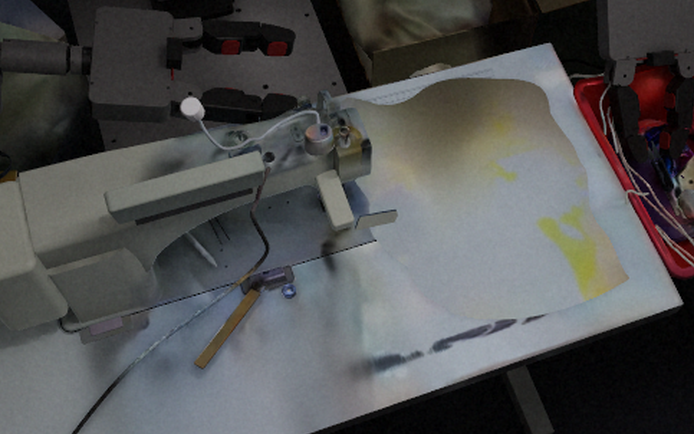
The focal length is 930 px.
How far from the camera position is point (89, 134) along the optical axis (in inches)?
87.54

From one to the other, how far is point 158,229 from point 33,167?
0.931 m

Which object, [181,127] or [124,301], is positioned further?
[181,127]

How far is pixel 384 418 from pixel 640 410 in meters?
0.588

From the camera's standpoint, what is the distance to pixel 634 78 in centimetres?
162.2

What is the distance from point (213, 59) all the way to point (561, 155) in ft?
2.805

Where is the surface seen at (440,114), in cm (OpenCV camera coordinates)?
(15.8, -17.4, 156.4)

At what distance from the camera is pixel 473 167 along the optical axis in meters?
1.512

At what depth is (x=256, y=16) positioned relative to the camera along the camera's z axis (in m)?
2.092

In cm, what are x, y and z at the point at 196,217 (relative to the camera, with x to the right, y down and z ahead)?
(-20.4, 0.1, 128.4)

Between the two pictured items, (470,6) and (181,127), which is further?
(470,6)

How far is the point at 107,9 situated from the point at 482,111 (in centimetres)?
62.4

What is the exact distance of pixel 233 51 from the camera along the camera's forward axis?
1.464 m

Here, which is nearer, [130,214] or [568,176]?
[130,214]

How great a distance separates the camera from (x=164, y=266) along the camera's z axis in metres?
1.444

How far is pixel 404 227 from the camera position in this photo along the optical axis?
1466mm

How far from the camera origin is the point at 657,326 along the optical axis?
2197mm
